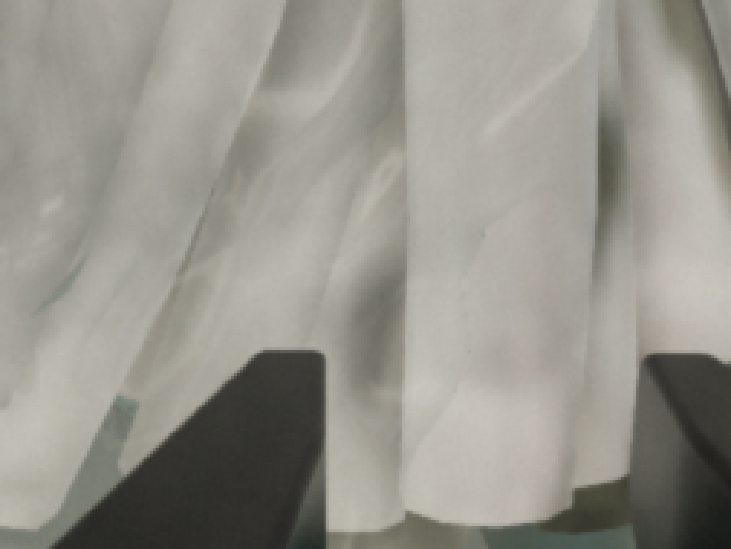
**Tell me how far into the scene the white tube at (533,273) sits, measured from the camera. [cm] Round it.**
The depth is 12 centimeters.

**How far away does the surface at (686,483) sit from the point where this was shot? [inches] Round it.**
About 4 inches.

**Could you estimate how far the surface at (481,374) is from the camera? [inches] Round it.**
5 inches from the camera.

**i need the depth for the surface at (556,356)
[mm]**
Somewhere near 119 millimeters.

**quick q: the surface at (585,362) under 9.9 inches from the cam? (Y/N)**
Y

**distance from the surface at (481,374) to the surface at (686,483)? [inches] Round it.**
That's roughly 1 inch.

